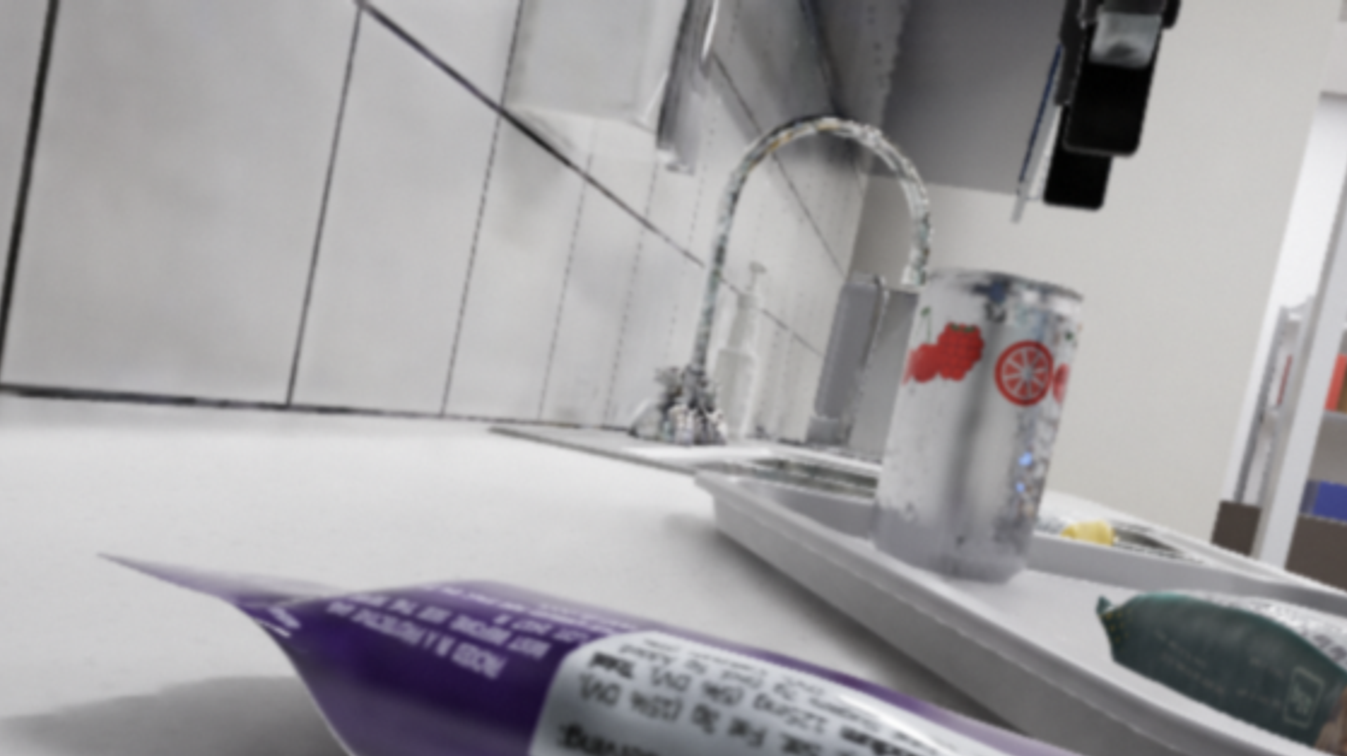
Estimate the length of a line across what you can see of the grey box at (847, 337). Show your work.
Real size ≈ 24.9 cm
Endpoints: (829, 418), (861, 282)
Size in the image = √((861 - 829)² + (418 - 282)²) = 140 px
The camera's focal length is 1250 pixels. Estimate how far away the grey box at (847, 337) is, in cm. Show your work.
Depth = focal length · real size / size in the image = 1250 · 24.9 / 140 = 222.3 cm
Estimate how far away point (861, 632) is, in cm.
29.8
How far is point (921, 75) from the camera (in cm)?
200.8
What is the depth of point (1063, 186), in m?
0.472
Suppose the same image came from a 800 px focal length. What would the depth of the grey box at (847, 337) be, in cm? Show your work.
Depth = focal length · real size / size in the image = 800 · 24.9 / 140 = 142.3 cm
